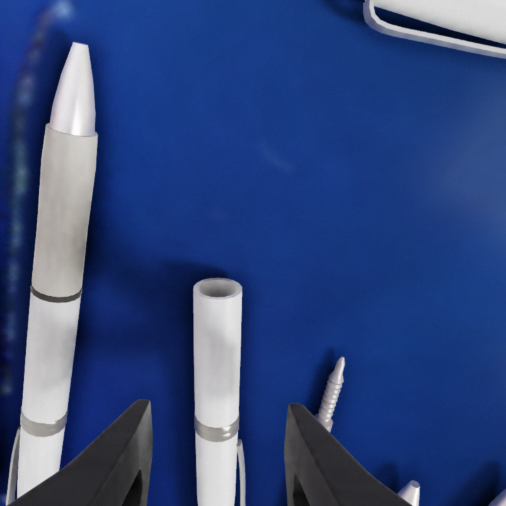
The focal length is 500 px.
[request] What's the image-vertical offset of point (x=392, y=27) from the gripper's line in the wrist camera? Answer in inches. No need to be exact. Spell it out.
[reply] up by three inches
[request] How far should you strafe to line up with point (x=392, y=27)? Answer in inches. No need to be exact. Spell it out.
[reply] right by one inch
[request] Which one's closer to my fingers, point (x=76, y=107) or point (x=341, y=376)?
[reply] point (x=341, y=376)
